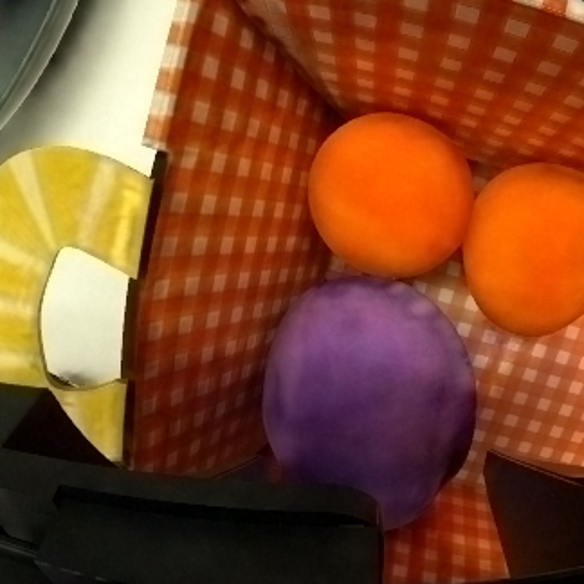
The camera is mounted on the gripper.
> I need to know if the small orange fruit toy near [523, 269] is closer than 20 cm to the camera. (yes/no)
yes
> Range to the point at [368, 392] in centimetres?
13.2
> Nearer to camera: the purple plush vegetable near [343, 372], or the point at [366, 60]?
point at [366, 60]
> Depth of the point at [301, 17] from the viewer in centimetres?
10.0
